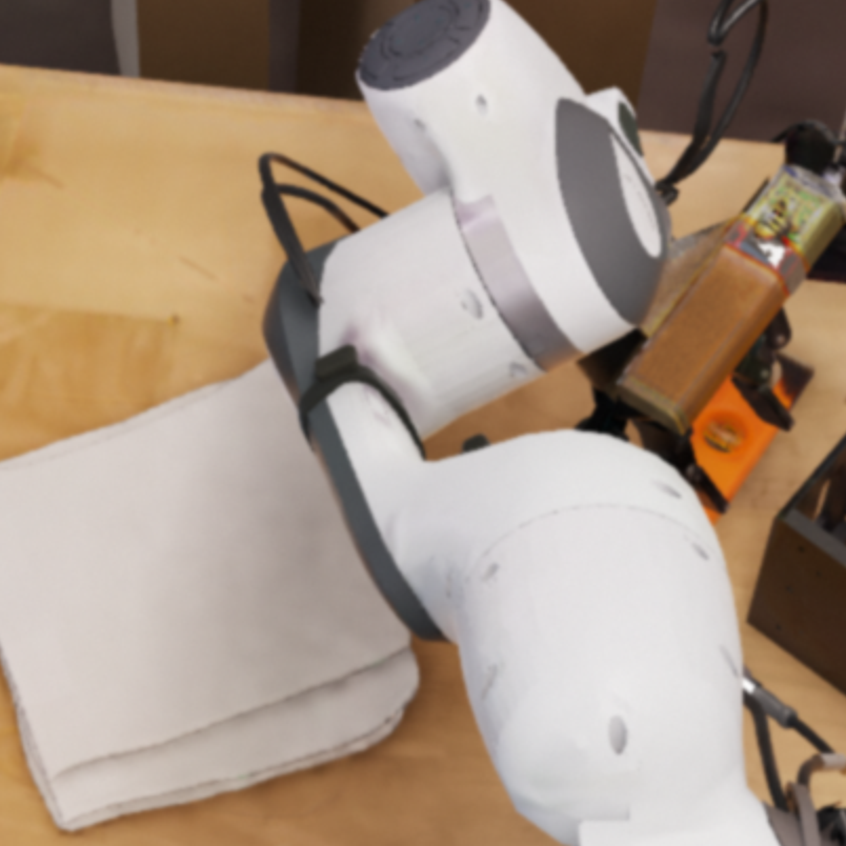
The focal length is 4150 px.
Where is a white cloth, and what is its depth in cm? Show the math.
Pixel: (97, 590)
Endpoints: (117, 423), (251, 786)
Span in pixels = √((251 − 117)² + (786 − 423)²) = 387 px
Physical span ≈ 21.0 cm
Distance from the camera = focal length × physical span / span in pixels = 4150 × 21.0 / 387 = 225.2 cm
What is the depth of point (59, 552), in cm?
216.0
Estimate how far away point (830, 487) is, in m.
2.100
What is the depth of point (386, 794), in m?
2.106
